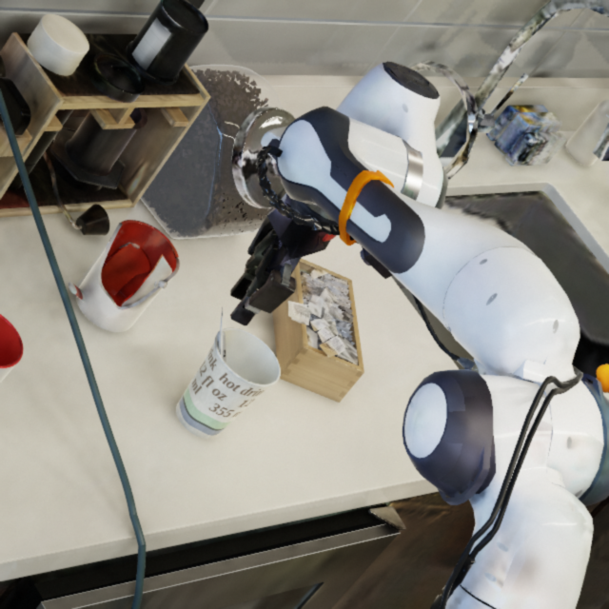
nearer item, the paper cup at (244, 365) vs the point at (465, 419): the point at (465, 419)
nearer item, the point at (478, 177) vs the black container at (155, 46): the black container at (155, 46)
nearer item, the point at (278, 550) vs the point at (457, 112): the point at (278, 550)
viewer distance to the point at (270, 9): 3.10 meters
the point at (381, 317) z distance from camera: 3.16 meters
Distance (the paper cup at (244, 365), the point at (270, 9)): 0.56 meters
